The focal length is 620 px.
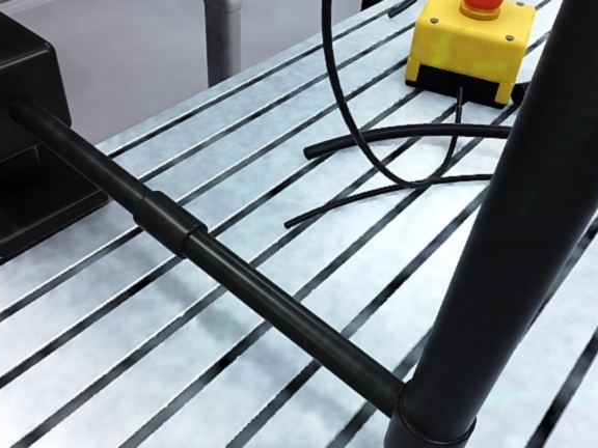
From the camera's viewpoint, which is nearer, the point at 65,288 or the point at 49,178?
the point at 65,288

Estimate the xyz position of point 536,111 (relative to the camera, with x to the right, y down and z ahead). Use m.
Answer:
(0.044, -0.021, 0.114)

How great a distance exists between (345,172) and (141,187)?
15.6 cm

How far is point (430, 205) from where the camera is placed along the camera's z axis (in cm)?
36.0

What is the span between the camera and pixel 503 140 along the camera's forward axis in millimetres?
414

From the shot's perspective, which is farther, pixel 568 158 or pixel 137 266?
pixel 137 266

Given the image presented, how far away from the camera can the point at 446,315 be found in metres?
0.160

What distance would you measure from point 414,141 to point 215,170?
13.5cm

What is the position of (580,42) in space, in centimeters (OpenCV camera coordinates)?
(4.7, -3.0, 10.1)

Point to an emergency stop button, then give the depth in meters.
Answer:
(497,30), 0.413 meters

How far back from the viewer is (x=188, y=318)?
0.963 ft

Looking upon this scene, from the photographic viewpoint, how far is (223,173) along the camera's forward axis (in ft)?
1.222

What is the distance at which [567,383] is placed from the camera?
0.919ft

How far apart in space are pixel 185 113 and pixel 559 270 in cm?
31.9

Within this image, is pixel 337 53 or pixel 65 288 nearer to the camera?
pixel 65 288

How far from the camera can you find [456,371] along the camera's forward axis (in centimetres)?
16.6

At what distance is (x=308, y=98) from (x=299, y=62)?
0.163ft

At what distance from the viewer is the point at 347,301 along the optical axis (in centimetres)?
30.4
